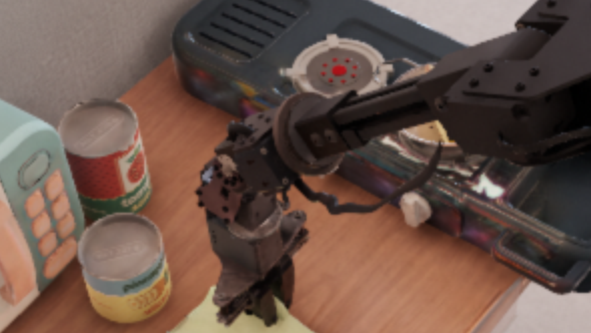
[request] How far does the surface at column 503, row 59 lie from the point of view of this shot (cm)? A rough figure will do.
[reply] It's about 54 centimetres away.
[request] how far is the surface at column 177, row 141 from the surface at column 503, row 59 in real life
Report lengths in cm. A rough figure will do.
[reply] Close to 53 centimetres.
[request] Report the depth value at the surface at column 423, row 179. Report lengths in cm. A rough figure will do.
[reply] 64 centimetres.
